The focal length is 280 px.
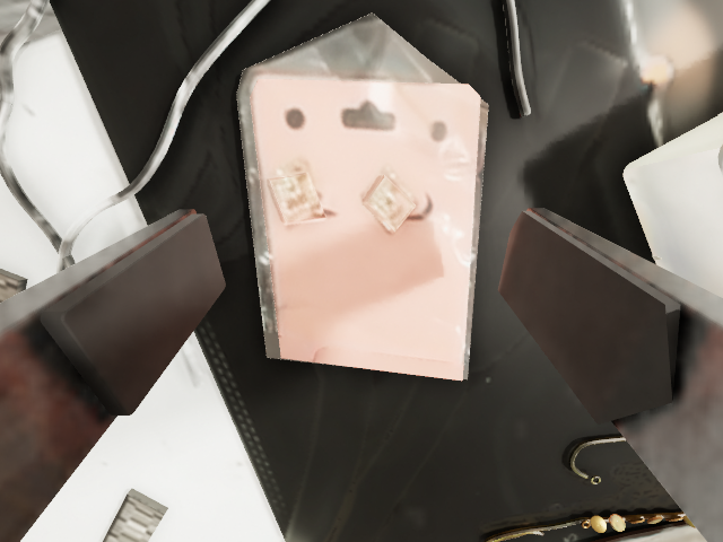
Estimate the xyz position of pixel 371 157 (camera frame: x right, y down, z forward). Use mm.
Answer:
(3, -38, 94)

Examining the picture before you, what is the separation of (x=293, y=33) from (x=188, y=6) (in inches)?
1.37

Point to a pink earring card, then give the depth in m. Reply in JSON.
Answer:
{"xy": [357, 96], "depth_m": 0.091}

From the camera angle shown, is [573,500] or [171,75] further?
[573,500]

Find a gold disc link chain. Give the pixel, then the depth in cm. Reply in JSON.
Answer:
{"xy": [619, 524], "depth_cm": 12.5}

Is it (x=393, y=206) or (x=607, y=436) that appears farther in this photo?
(x=607, y=436)

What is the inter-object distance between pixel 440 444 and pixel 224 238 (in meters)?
0.123

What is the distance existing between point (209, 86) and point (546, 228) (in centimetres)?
11.1

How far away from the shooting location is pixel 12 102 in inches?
3.76

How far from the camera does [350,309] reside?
0.104 meters

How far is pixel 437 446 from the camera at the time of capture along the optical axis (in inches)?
4.79

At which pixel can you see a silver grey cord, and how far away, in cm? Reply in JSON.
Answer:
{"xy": [3, 75], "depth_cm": 9.1}

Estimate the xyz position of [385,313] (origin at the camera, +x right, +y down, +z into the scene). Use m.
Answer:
(0.009, 0.016, 0.105)

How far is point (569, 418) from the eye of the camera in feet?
0.393

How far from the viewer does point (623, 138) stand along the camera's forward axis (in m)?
0.099

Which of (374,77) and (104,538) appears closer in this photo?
(374,77)

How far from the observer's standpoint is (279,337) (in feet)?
0.348

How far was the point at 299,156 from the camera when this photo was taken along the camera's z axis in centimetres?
9.4

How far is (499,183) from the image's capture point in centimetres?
10.2

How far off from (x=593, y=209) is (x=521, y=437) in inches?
3.79
